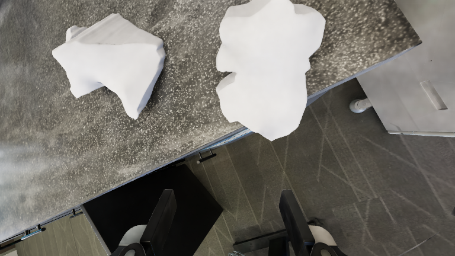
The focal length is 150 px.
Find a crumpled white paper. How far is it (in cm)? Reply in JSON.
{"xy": [269, 56], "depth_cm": 11.1}
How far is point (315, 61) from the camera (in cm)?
16.5
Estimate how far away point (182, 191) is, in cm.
96.9
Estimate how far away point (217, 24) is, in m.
0.20
